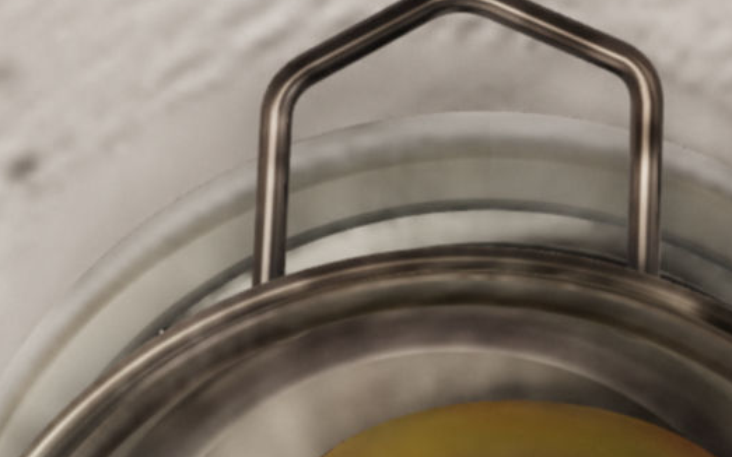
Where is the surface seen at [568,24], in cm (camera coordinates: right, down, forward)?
(1.8, -1.8, 12.2)

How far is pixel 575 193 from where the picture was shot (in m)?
0.155

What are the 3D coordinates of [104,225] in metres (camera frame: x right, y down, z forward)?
(-0.031, 0.000, 0.169)

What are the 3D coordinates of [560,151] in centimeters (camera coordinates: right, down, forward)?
(2.2, -0.9, 15.5)

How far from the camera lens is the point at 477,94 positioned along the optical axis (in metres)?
0.167

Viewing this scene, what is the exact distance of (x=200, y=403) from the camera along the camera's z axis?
0.481 ft

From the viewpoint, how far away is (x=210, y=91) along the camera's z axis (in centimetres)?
16.8

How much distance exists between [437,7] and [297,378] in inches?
1.78

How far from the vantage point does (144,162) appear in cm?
16.8

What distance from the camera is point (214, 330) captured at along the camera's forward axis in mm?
119

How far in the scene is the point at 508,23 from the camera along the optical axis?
4.84 inches

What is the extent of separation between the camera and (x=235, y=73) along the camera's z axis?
16.8 centimetres

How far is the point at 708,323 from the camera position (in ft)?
0.386
